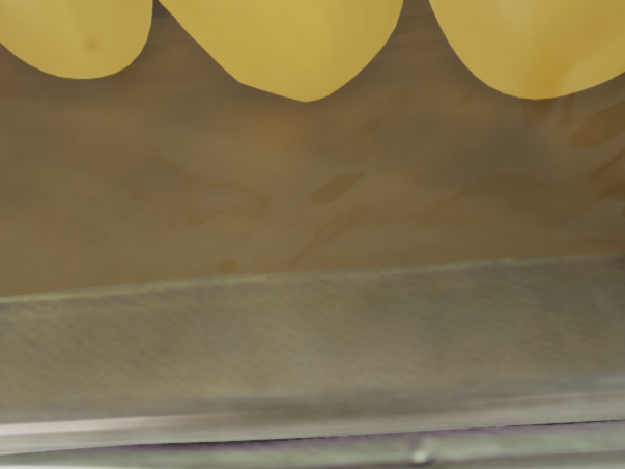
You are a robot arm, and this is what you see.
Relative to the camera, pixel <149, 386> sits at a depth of 8.0 centimetres.
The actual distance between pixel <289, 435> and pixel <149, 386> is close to 2.3 centimetres.
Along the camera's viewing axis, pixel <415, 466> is 7.9 centimetres out.
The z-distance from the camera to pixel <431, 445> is 8.0 centimetres.
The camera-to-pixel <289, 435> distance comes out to 8.0 centimetres.
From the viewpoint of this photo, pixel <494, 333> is 8.3 centimetres away.
